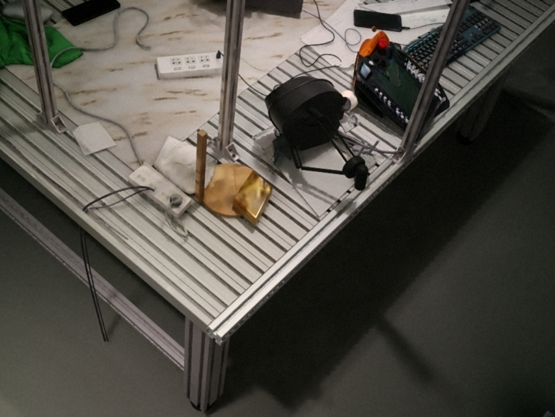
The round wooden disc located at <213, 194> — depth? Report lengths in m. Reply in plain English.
It's 2.07 m away.
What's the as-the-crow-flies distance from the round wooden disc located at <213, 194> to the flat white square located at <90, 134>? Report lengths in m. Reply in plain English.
I get 0.39 m.
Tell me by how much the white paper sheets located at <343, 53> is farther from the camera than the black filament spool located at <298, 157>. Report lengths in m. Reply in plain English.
About 0.37 m.
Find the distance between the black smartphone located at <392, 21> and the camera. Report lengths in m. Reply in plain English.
Roughly 2.56 m from the viewpoint.
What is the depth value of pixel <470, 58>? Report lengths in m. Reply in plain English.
I'd say 2.53 m.
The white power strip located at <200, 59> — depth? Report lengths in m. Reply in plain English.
The depth is 2.33 m.
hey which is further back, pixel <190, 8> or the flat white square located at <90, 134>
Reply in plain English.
Pixel <190, 8> is the more distant one.
